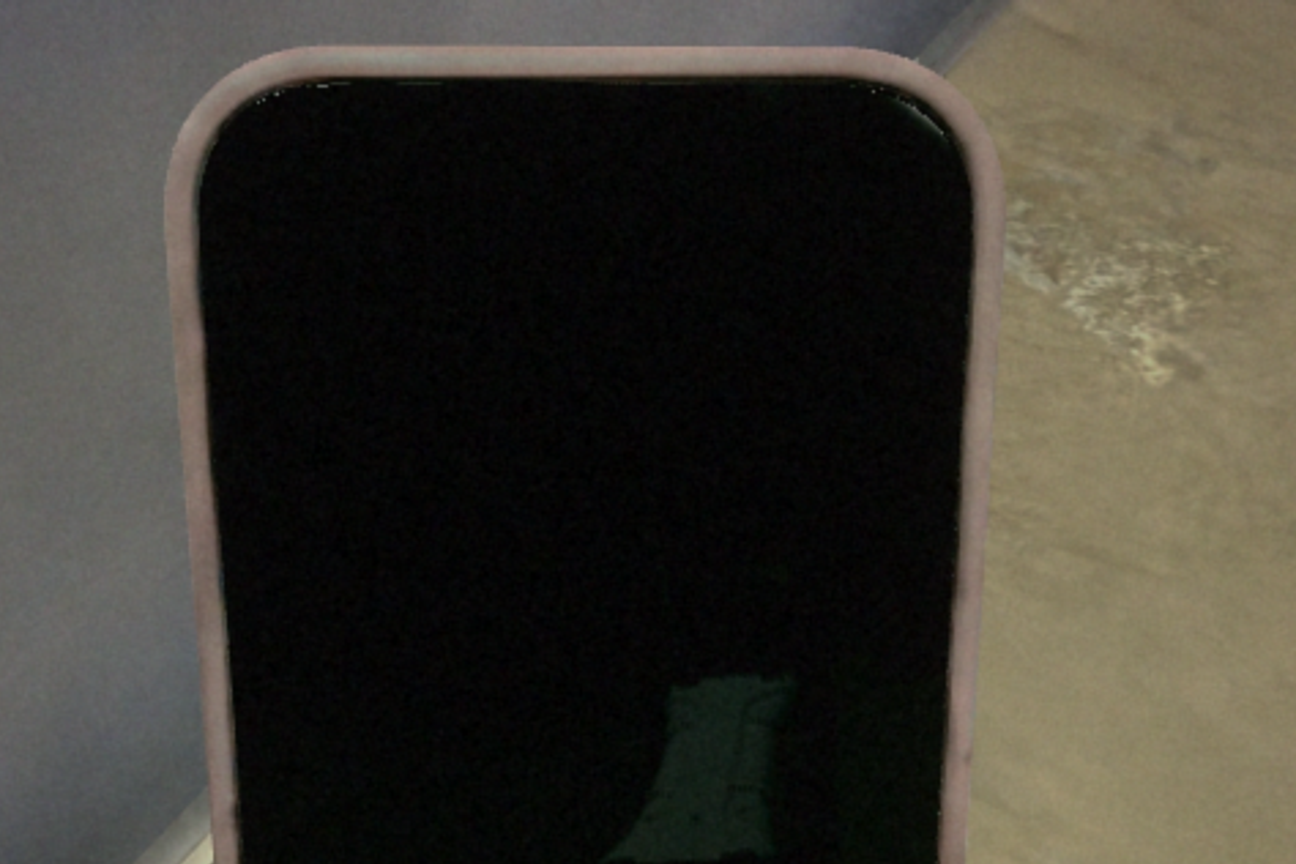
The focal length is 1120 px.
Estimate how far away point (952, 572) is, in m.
0.11
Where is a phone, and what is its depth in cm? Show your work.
Pixel: (567, 602)
Edge pixels: (186, 515), (986, 515)
Span in pixels = 986 − 186 = 800 px
Actual span ≈ 7.4 cm
Distance = focal length × actual span ÷ span in pixels = 1120 × 7.4 ÷ 800 = 10.4 cm
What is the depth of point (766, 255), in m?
0.10
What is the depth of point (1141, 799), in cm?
23.8
